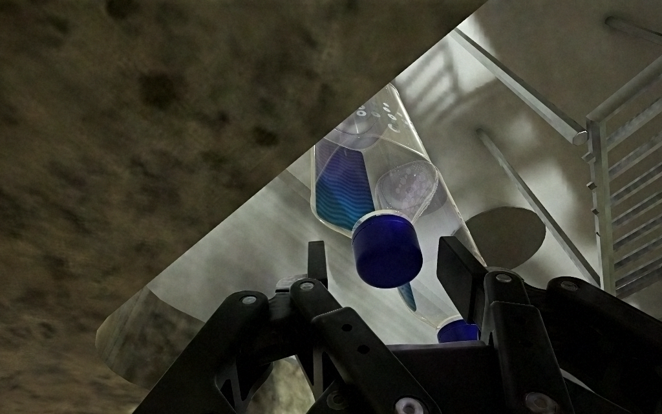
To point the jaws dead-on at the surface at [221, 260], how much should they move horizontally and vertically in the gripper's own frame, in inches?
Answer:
left 3.5 and down 1.1
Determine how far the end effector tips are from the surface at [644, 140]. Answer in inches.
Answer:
12.8
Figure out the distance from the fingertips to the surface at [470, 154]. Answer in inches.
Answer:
8.2
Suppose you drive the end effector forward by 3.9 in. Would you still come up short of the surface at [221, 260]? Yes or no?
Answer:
No.
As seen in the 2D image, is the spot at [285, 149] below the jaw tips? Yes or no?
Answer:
No.
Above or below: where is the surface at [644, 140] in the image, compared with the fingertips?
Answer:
Above.
